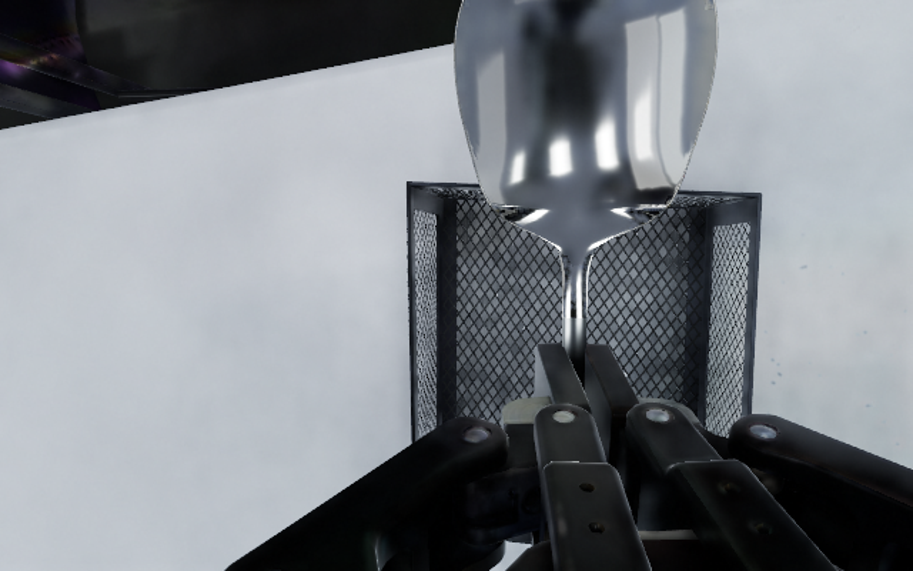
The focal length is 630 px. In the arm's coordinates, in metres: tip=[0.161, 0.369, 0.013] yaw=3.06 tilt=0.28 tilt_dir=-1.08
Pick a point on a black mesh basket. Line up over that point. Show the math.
Black mesh basket: pixel (698, 390)
Where the gripper would land: (565, 331)
Offset right in the image ≈ 0.050 m
Offset up in the image ≈ -0.021 m
Image right, in the arm's axes = (cos(yaw), sin(yaw)) = (cos(3.06), sin(3.06)) = (-0.997, 0.082)
Image up, in the arm's axes = (-sin(yaw), cos(yaw)) = (-0.082, -0.997)
Move = offset right · image right + offset up · image up = 0.050 · (-0.997, 0.082) + (-0.021) · (-0.082, -0.997) = (-0.048, 0.025) m
Target = tip + move = (0.161, 0.369) + (-0.048, 0.025) = (0.113, 0.394) m
Length of the move = √((-0.048)² + 0.025²) = 0.054 m
Lined up before the move (within 0.02 m)? 0.054 ≥ 0.02, so no
